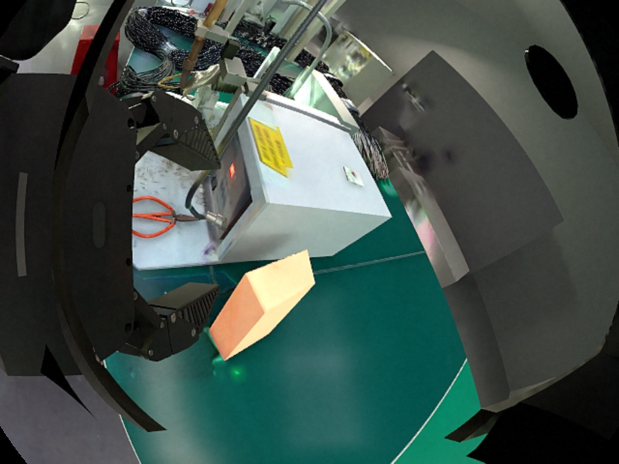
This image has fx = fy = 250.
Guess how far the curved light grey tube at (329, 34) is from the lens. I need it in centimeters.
34.0 cm

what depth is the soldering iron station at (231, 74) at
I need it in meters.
0.293 m

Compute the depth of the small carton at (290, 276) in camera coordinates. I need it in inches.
10.9 in

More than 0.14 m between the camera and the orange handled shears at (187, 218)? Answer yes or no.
yes

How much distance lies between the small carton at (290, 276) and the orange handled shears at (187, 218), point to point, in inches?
6.9 in

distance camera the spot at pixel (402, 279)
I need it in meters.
0.640 m

